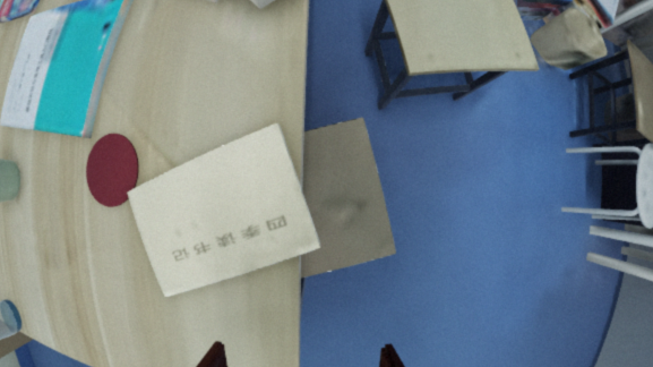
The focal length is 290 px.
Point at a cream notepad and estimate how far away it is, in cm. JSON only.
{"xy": [228, 236], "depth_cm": 27.6}
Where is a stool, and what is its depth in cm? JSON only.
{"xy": [464, 13], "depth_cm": 54.2}
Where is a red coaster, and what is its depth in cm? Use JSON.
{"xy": [108, 187], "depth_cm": 28.8}
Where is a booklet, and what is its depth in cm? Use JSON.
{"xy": [53, 60], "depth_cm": 26.4}
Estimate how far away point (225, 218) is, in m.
0.275
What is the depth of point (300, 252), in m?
0.276
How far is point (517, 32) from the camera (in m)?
0.542
